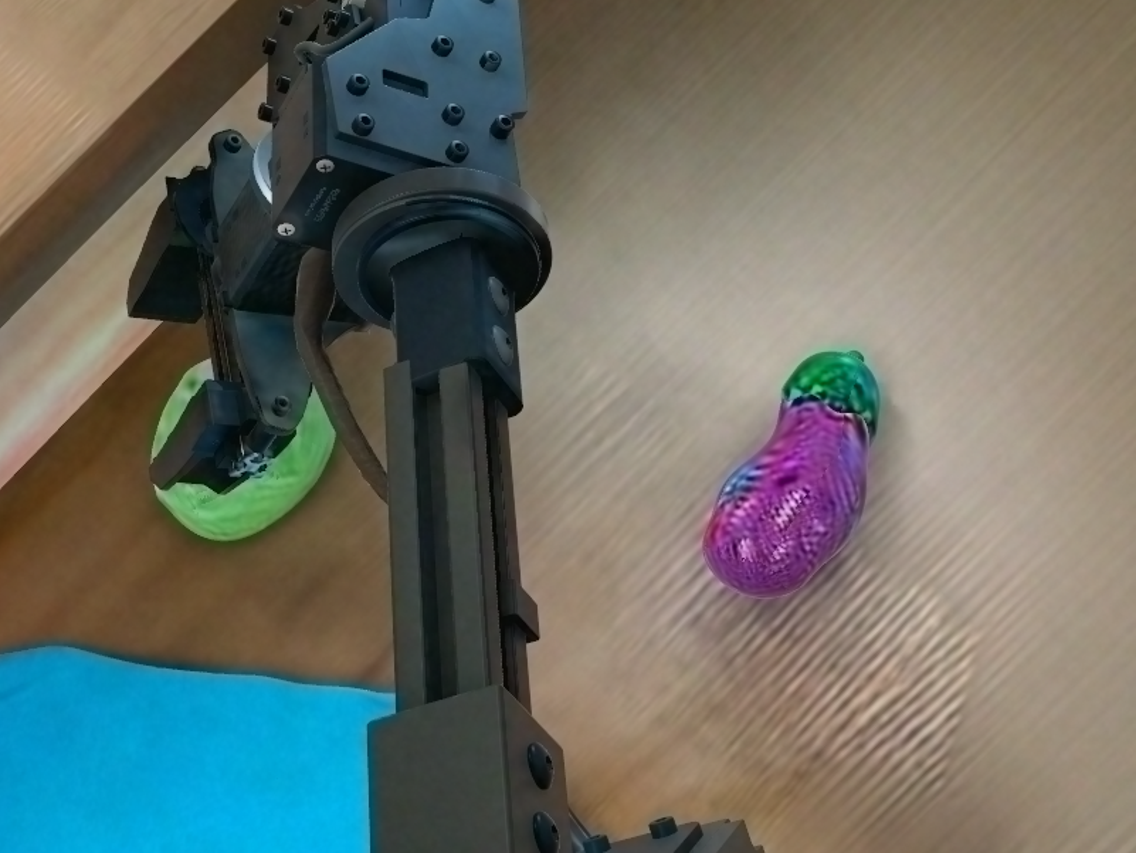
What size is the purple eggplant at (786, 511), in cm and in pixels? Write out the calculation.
Real span ≈ 7.1 cm
Edges: (737, 593), (871, 371)
Apparent span = √((871 − 737)² + (593 − 371)²) = 259 px
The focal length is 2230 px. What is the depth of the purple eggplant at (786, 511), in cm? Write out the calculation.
Distance = focal length × real span / apparent span = 2230 × 7.1 / 259 = 61.1 cm
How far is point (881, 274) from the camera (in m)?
0.629
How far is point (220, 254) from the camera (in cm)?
62.1
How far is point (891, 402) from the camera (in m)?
0.611
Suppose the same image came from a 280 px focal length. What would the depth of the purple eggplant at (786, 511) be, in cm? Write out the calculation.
Distance = focal length × real span / apparent span = 280 × 7.1 / 259 = 7.7 cm
